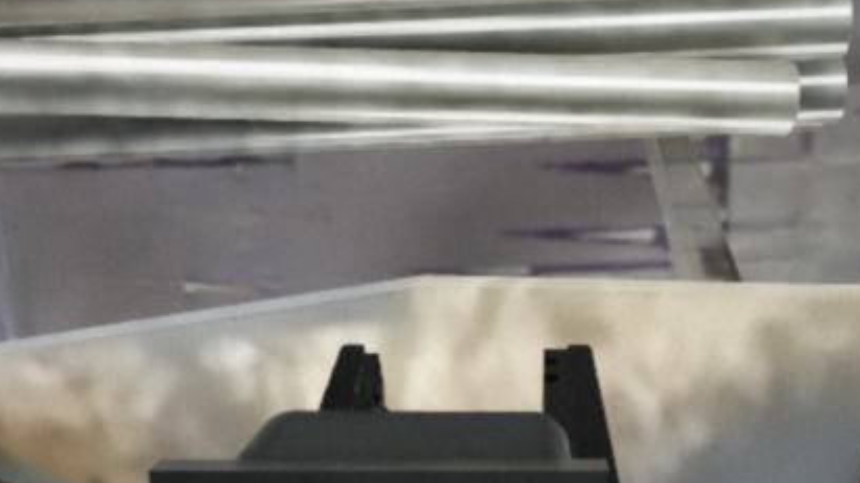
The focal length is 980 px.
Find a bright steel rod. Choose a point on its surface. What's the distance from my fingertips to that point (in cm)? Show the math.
Where the fingertips would meet: at (467, 387), depth: about 15.2 cm
Bright steel rod: at (258, 86), depth: about 18.1 cm
Ahead = object depth - fingertip depth = 18.1 - 15.2 = 2.9 cm
Right of the fingertips: about -4.0 cm
Down from the fingertips: about -5.3 cm
Distance = sqrt(ahead^2 + right^2 + down^2) = sqrt(2.9^2 + (-4.0)^2 + (-5.3)^2) = 7.2 cm
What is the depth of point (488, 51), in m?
0.191
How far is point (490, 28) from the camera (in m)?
0.190
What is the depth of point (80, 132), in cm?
20.1
